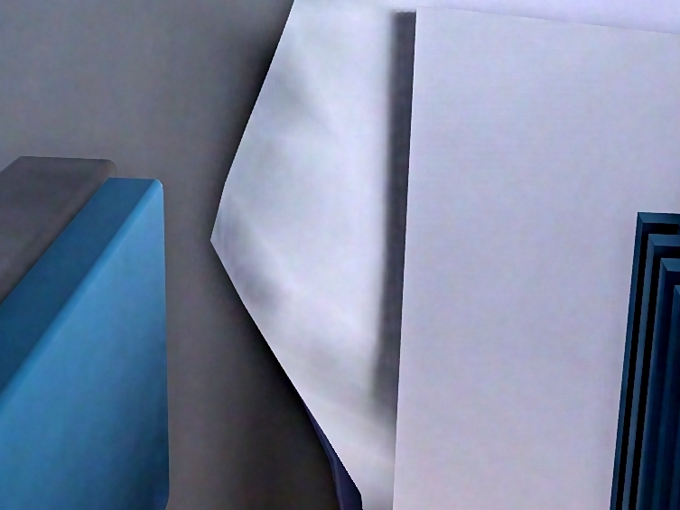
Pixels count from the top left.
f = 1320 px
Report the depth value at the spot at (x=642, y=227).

It's 73 mm away.

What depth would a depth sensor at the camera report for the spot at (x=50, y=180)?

It's about 74 mm away.

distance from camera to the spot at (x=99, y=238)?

That's 66 mm.

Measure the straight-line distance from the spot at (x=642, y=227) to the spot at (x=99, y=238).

I'd say 30 mm.

